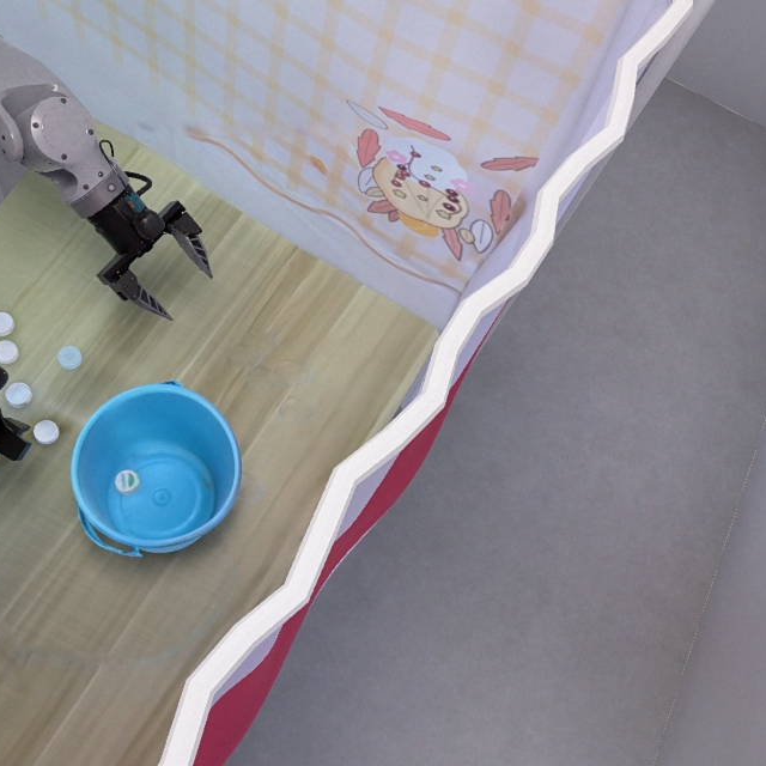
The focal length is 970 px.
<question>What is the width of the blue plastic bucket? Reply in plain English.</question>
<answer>It's about 0.21 meters across.</answer>
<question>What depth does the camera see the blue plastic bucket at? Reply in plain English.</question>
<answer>The blue plastic bucket sits about 1.30 meters away.</answer>
